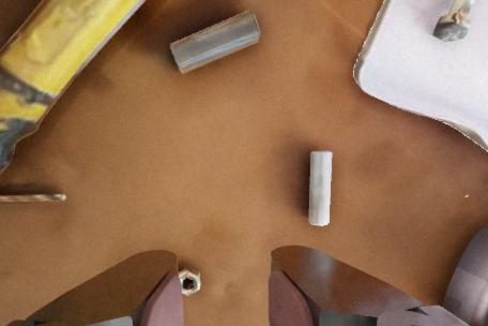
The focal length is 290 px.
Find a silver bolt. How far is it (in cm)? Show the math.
Location: (458, 26)
Edges: (447, 15), (470, 26)
Span in pixels = √((470 − 447)² + (26 − 15)²) = 25 px
Actual span ≈ 1.1 cm
Depth = focal length × actual span ÷ span in pixels = 290 × 1.1 ÷ 25 = 12.8 cm
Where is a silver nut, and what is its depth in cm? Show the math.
Location: (195, 284)
Edges: (189, 267), (189, 295)
Span in pixels = 295 − 267 = 28 px
Actual span ≈ 1.6 cm
Depth = focal length × actual span ÷ span in pixels = 290 × 1.6 ÷ 28 = 16.6 cm
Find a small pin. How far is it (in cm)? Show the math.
Location: (321, 210)
Edges: (319, 225), (321, 151)
Span in pixels = √((321 − 319)² + (225 − 151)²) = 74 px
Actual span ≈ 3.8 cm
Depth = focal length × actual span ÷ span in pixels = 290 × 3.8 ÷ 74 = 14.9 cm
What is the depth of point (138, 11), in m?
0.140
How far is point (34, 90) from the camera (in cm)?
12.8
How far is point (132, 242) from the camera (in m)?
0.163
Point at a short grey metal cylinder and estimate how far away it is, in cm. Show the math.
Location: (229, 33)
Edges: (174, 60), (257, 24)
Span in pixels = √((257 − 174)² + (60 − 24)²) = 90 px
Actual span ≈ 4.1 cm
Depth = focal length × actual span ÷ span in pixels = 290 × 4.1 ÷ 90 = 13.2 cm
